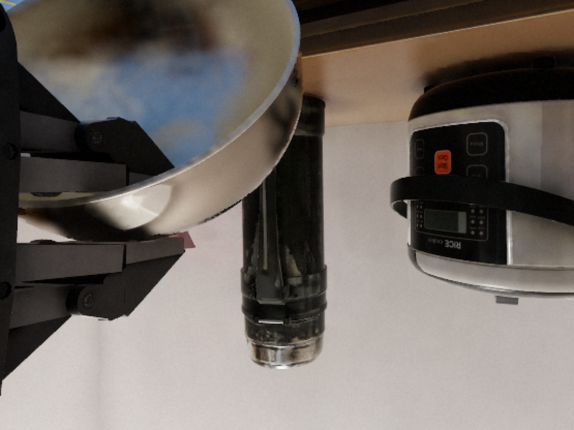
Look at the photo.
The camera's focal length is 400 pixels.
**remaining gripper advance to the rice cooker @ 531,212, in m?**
0.174

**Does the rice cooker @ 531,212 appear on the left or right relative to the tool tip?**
right

